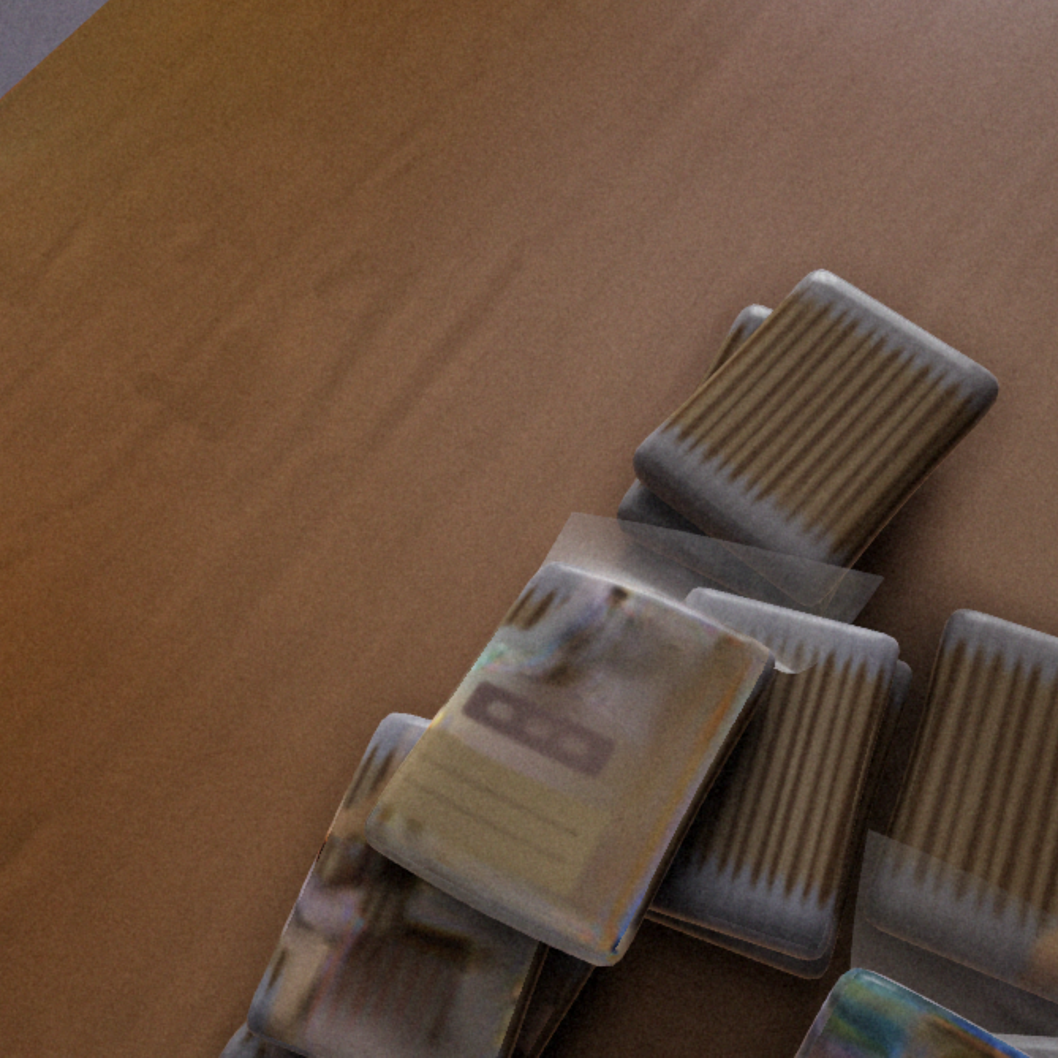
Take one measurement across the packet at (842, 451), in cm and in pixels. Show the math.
Real span ≈ 5.2 cm
Opposite edges: (733, 354), (902, 505)
Apparent span = √((902 − 733)² + (505 − 354)²) = 227 px
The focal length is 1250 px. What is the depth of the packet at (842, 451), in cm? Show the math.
Distance from the camera = focal length × real span / apparent span = 1250 × 5.2 / 227 = 28.6 cm
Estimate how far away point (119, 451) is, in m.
0.341
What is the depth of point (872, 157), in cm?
35.4
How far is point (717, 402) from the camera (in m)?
0.288
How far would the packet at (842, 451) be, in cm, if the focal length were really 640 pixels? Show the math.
Distance from the camera = focal length × real span / apparent span = 640 × 5.2 / 227 = 14.7 cm
